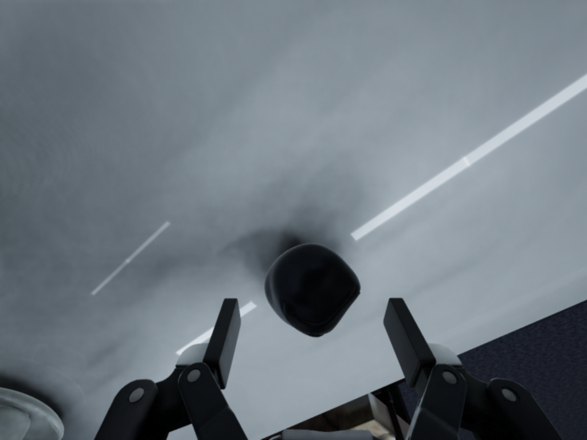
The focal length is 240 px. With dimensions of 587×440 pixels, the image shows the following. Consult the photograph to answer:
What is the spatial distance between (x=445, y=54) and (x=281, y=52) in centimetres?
8.2

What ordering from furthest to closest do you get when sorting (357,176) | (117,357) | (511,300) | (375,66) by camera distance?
(117,357), (511,300), (357,176), (375,66)

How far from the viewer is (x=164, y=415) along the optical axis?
8.7cm

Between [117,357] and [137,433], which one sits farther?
[117,357]

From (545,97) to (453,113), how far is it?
0.156 feet

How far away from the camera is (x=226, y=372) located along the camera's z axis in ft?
0.365

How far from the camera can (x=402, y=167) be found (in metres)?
0.142

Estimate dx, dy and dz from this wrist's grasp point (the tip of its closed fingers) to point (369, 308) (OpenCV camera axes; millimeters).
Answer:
(52, 27, 46)

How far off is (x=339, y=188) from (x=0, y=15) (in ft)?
0.618

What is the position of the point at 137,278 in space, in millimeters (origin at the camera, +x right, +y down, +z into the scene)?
(-120, 45, 181)

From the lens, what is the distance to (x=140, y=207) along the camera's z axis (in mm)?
155

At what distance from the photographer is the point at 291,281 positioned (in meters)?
0.128

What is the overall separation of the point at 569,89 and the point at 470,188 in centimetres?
6.5

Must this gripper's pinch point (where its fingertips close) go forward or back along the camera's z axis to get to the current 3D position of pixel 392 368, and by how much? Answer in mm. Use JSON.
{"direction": "forward", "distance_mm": 81}

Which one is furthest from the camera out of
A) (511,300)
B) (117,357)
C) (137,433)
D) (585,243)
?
(117,357)

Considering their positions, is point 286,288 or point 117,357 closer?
point 286,288

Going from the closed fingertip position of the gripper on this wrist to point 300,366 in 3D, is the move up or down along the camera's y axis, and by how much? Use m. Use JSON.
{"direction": "down", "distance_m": 0.097}

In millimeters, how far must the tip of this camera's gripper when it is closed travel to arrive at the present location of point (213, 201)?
86

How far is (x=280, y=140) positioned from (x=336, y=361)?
8.22 inches

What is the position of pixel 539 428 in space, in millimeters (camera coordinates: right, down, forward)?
(80, 68, 77)

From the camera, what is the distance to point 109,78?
122 millimetres

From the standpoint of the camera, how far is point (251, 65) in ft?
0.393

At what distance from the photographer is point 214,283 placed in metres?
0.184

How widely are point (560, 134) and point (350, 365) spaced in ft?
0.766

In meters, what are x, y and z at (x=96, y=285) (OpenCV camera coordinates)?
(-0.155, 0.052, 0.185)

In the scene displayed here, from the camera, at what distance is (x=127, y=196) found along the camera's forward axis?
0.498ft
